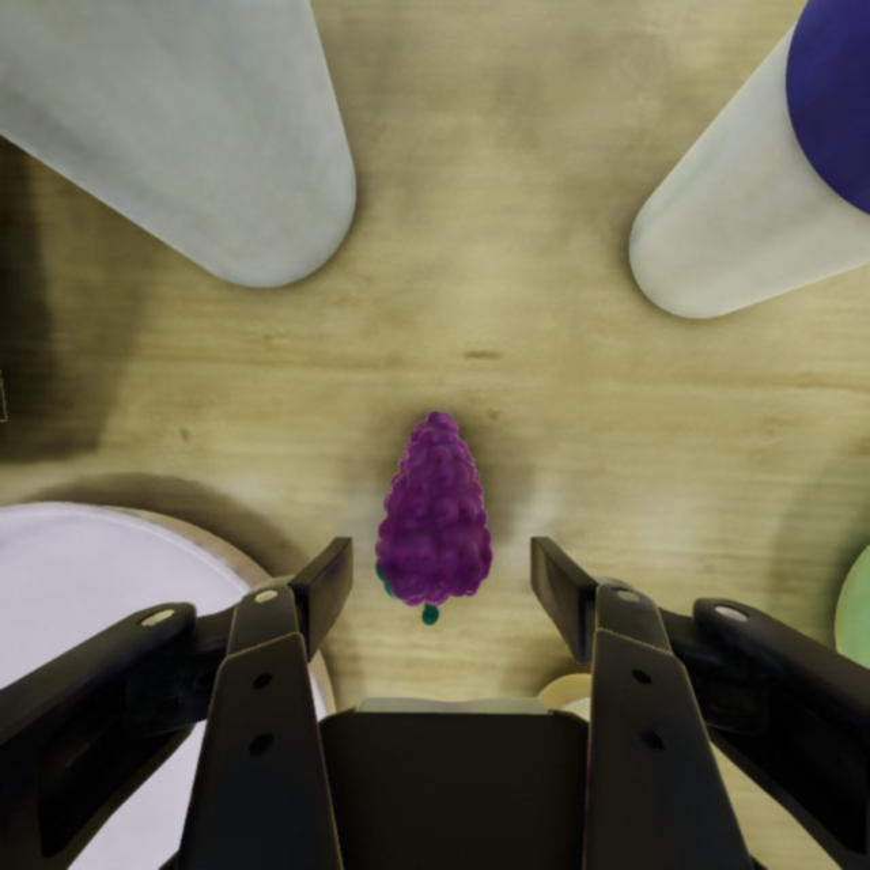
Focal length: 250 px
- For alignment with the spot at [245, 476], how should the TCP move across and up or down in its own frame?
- left: 0.101 metres, then up: 0.032 metres
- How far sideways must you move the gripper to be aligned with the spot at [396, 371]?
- left: 0.023 metres
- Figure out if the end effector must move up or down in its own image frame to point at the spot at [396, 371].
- up
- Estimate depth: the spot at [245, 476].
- 0.130 metres
